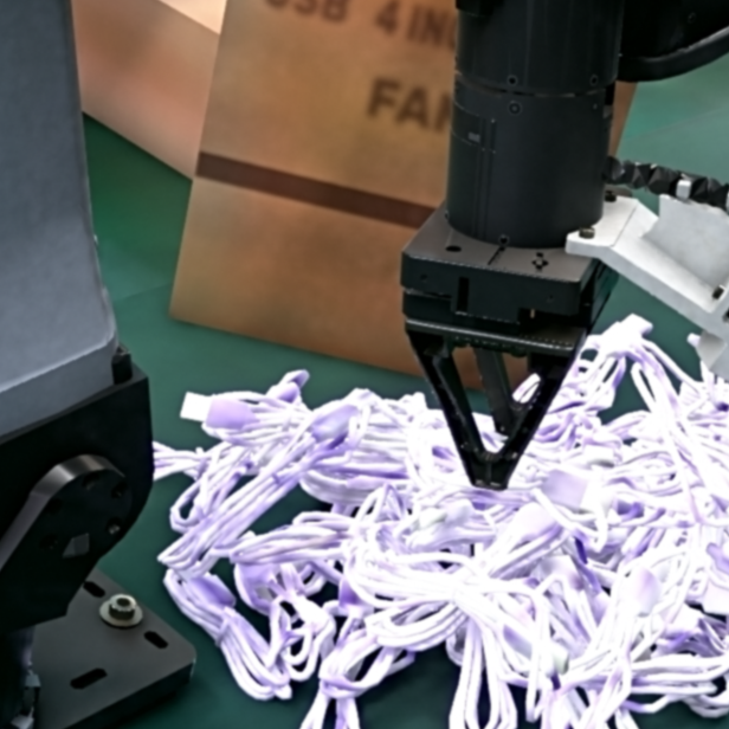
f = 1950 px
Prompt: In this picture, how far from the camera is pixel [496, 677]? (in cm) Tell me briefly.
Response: About 73.2 cm.

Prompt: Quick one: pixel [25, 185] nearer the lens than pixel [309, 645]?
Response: Yes.

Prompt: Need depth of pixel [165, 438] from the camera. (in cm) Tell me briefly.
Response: About 86.7 cm from the camera.

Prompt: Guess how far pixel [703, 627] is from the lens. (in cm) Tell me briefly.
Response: About 76.3 cm from the camera.

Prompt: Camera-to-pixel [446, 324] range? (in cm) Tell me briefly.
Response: Its depth is about 68.9 cm.

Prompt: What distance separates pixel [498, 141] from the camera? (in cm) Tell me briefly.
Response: Pixel [498, 141] sits about 66.9 cm away.

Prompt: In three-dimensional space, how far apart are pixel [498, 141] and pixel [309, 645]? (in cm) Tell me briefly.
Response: Around 20.3 cm, point to point.

